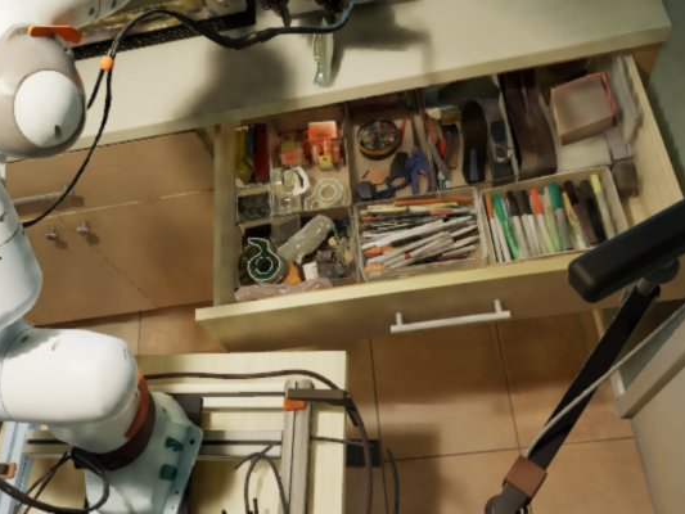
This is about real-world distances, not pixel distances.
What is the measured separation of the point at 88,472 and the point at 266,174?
62.4cm

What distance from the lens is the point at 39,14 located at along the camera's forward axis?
24.78 inches

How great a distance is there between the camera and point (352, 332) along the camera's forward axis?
119.5 cm

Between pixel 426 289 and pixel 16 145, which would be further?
pixel 426 289

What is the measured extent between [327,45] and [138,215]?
61.9cm

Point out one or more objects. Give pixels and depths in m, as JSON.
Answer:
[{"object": "green tape dispenser", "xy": [321, 48], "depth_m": 1.120}]

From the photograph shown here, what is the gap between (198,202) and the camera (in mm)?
1473

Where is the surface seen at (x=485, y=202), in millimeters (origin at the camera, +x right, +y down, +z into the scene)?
(263, -101, 1251)

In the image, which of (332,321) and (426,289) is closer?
(426,289)

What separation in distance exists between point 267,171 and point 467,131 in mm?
389

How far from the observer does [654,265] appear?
1.678 feet

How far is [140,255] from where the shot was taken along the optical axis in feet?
5.474

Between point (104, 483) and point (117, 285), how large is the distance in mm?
986

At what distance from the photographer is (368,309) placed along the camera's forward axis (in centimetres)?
110.2

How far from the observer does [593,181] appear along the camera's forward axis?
1199mm

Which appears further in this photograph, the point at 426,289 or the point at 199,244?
the point at 199,244

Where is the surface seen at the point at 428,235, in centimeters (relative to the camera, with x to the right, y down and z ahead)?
(15.3, -3.8, 120.5)

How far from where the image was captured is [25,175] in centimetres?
132.5
